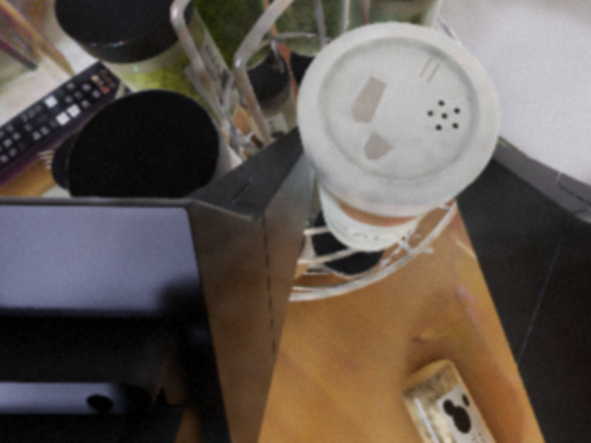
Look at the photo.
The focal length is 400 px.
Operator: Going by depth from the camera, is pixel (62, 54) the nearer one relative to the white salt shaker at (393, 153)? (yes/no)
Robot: No.
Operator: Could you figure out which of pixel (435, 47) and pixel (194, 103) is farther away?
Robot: Pixel (194, 103).
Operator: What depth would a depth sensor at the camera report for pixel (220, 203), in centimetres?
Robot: 6.5 centimeters.
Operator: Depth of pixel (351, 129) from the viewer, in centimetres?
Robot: 7.6 centimeters.
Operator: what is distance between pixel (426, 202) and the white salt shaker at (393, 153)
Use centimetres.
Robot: 1.1 centimeters.
